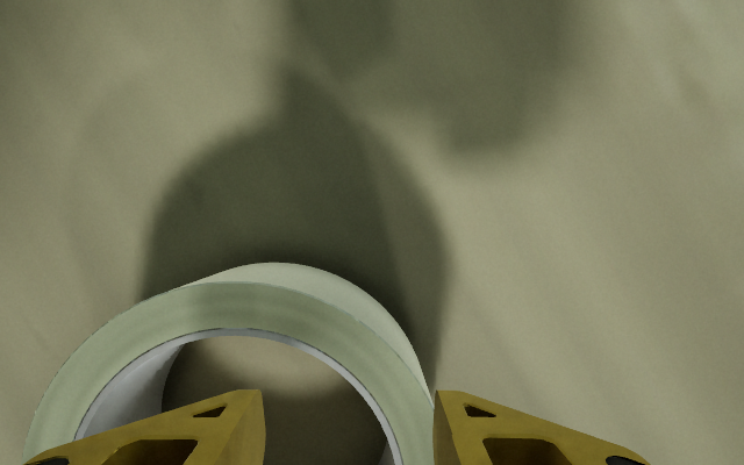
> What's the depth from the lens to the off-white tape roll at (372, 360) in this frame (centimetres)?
11.2 centimeters
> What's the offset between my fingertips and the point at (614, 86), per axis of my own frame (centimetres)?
right: 8.5 centimeters, up: 4.9 centimeters, forward: 9.2 centimeters
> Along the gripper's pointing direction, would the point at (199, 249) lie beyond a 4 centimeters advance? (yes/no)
yes
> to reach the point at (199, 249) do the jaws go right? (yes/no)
no
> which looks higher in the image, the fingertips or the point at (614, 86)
the point at (614, 86)
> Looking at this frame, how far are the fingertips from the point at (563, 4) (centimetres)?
14.3 centimeters
